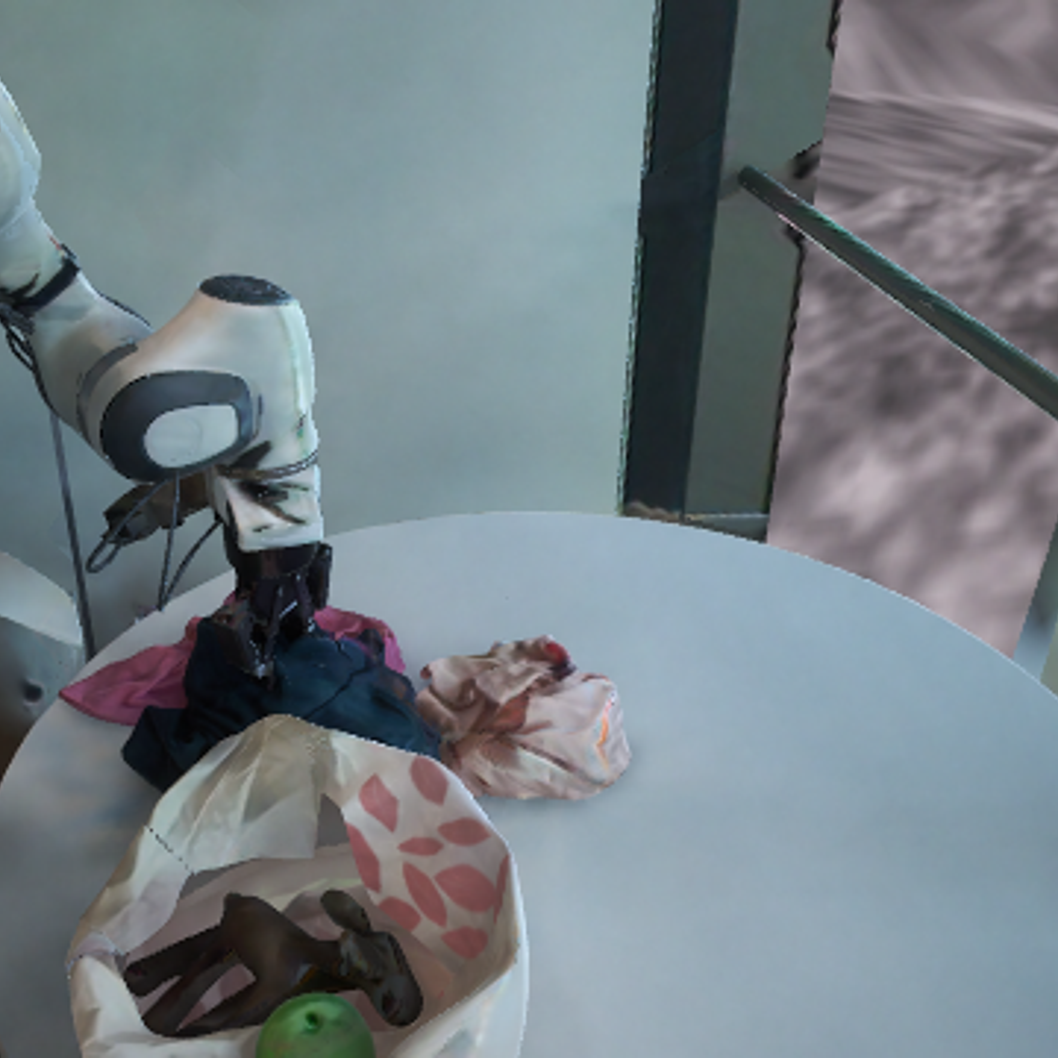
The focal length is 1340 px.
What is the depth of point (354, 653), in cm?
117.1
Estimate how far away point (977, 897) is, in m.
1.059
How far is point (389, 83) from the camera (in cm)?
203.8
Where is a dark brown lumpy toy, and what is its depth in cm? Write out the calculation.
Position in the image: (310, 962)
Opposite edges: (123, 971), (405, 956)
Span in pixels = sqrt((405 - 123)^2 + (971 - 956)^2) = 282 px
Physical span ≈ 20.5 cm
Depth = focal length * physical span / span in pixels = 1340 * 20.5 / 282 = 97.4 cm
